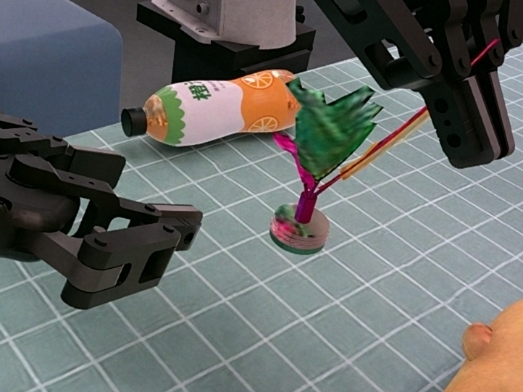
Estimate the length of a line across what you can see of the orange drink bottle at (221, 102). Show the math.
Real size ≈ 5.6 cm
Edge pixels: (218, 81), (226, 135)
Apparent size = √((226 − 218)² + (135 − 81)²) = 55 px
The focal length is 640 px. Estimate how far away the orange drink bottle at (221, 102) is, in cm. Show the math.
Depth = focal length × real size ÷ apparent size = 640 × 5.6 ÷ 55 = 65.2 cm
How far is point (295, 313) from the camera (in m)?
0.49
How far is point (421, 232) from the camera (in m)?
0.59
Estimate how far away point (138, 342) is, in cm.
45.0
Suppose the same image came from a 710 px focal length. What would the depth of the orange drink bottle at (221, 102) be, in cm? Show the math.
Depth = focal length × real size ÷ apparent size = 710 × 5.6 ÷ 55 = 72.3 cm
